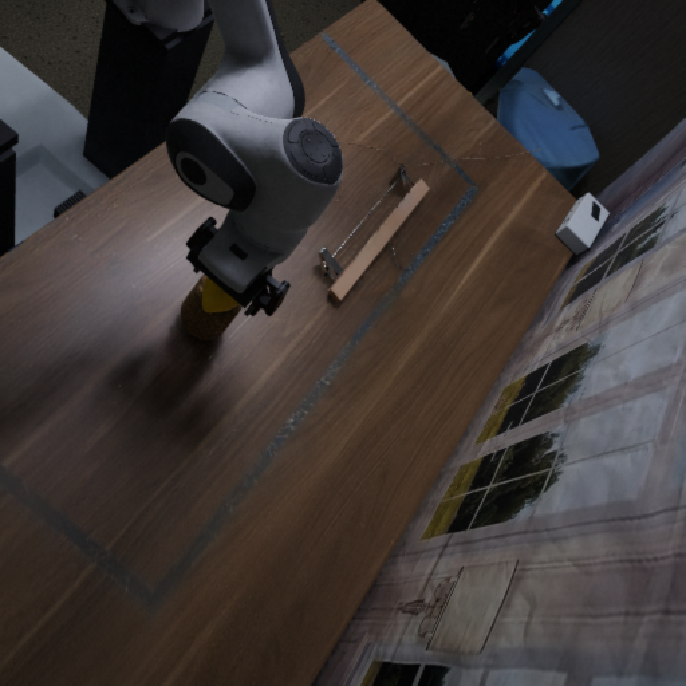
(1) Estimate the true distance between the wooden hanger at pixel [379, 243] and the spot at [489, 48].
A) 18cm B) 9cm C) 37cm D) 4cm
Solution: C) 37cm
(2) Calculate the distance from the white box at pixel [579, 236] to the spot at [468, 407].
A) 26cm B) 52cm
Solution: B) 52cm
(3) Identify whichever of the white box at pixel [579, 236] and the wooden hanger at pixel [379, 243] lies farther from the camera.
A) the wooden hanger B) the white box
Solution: B) the white box
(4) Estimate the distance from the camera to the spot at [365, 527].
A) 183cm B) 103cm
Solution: B) 103cm
